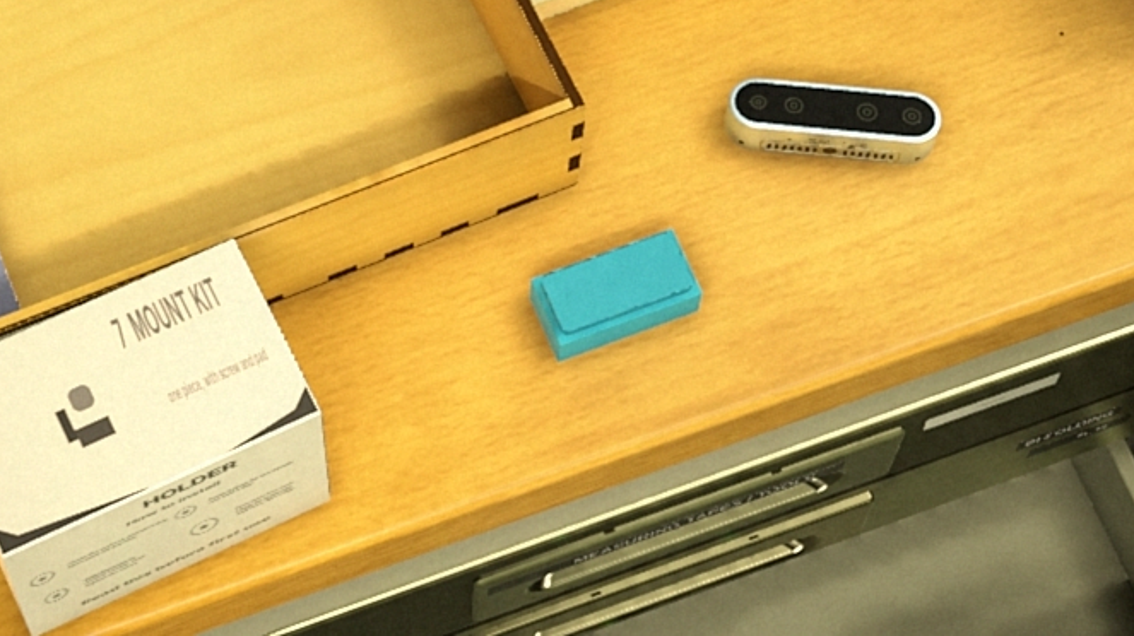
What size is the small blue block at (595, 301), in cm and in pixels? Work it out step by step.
True size ≈ 6.6 cm
Endpoints: (540, 322), (690, 267)
Size in the image = √((690 − 540)² + (322 − 267)²) = 160 px
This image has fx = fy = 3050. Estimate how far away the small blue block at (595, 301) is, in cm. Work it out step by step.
Depth = focal length × true size ÷ size in the image = 3050 × 6.6 ÷ 160 = 125.8 cm
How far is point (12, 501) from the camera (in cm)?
114.0
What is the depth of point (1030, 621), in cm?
156.6
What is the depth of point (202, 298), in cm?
117.8
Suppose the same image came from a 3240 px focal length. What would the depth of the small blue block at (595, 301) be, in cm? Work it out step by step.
Depth = focal length × true size ÷ size in the image = 3240 × 6.6 ÷ 160 = 133.7 cm
